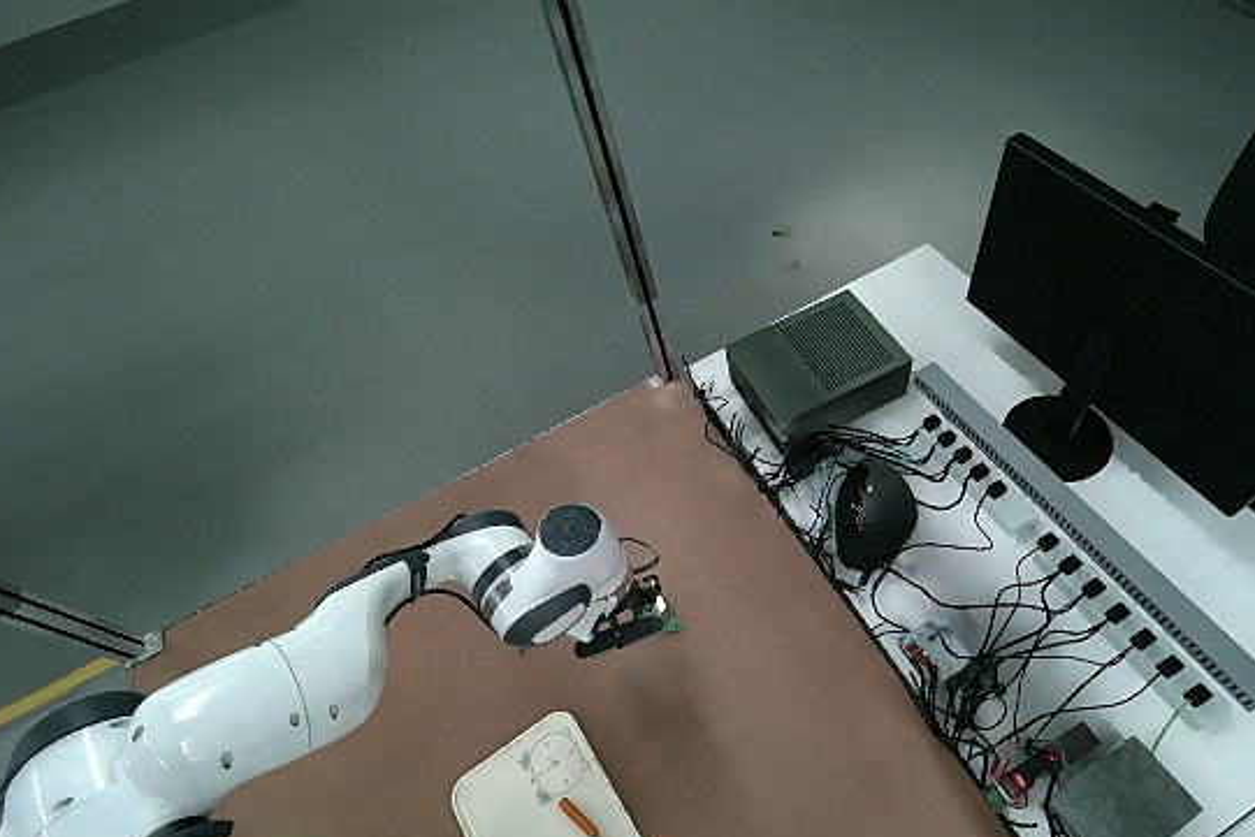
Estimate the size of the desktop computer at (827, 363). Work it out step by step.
Actual span ≈ 31.6 cm
Edges: (747, 404), (888, 333)
Apparent span = sqrt((888 - 747)^2 + (404 - 333)^2) = 158 px
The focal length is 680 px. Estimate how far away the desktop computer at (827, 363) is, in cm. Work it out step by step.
Distance = focal length * actual span / apparent span = 680 * 31.6 / 158 = 136.0 cm
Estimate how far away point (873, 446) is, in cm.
136.9
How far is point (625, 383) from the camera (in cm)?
249.7
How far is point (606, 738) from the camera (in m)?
1.116
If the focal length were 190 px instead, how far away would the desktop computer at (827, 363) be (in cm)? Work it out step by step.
Distance = focal length * actual span / apparent span = 190 * 31.6 / 158 = 38.0 cm
